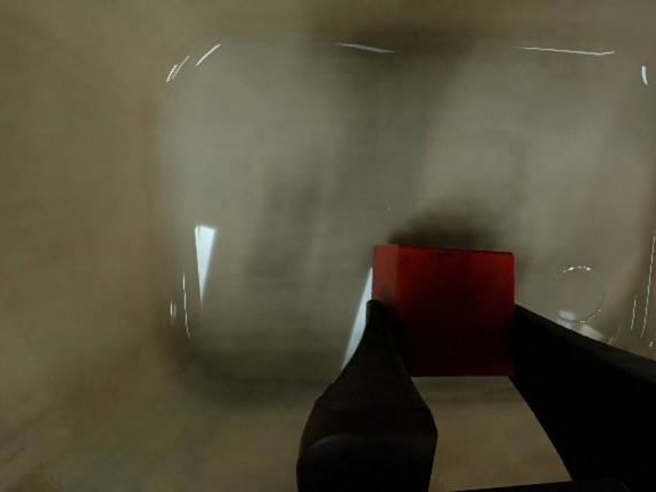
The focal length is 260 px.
Order the red block at (x=476, y=308) and the spot at (x=546, y=441) by distance to the camera: which is closest?
=> The red block at (x=476, y=308).
depth from camera for the spot at (x=357, y=283)
=> Roughly 16.0 cm.
distance camera the spot at (x=558, y=445)
=> Roughly 7.6 cm.
What's the distance between the spot at (x=546, y=441) and the red block at (x=476, y=308)?
=> Roughly 10.5 cm.
